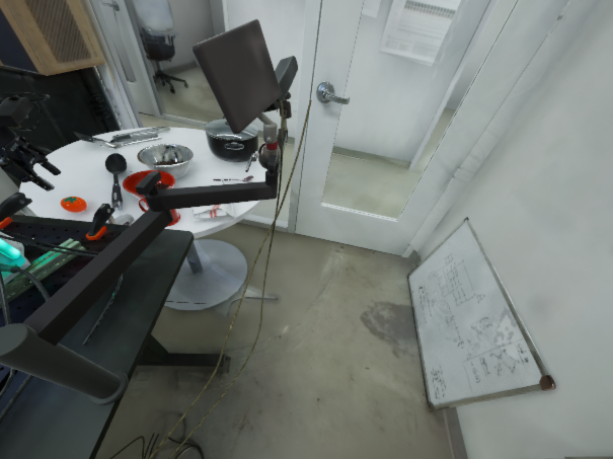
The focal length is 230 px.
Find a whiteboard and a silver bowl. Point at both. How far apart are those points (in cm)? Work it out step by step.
Whiteboard: pixel (486, 339), depth ≈ 97.5 cm
Silver bowl: pixel (148, 153), depth ≈ 92.8 cm
Difference in the image plane ≈ 163.0 cm
Depth difference = 97.5 − 92.8 = 4.7 cm
Total distance = √(difference in the image plane² + depth difference²) = √(163.0² + 4.7²) = 163.1 cm
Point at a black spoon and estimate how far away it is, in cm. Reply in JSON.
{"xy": [120, 167], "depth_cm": 92.3}
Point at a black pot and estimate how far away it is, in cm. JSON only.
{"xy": [237, 152], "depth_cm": 104.6}
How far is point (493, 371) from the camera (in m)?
0.91
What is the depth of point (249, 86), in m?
0.33
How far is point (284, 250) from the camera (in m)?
1.75
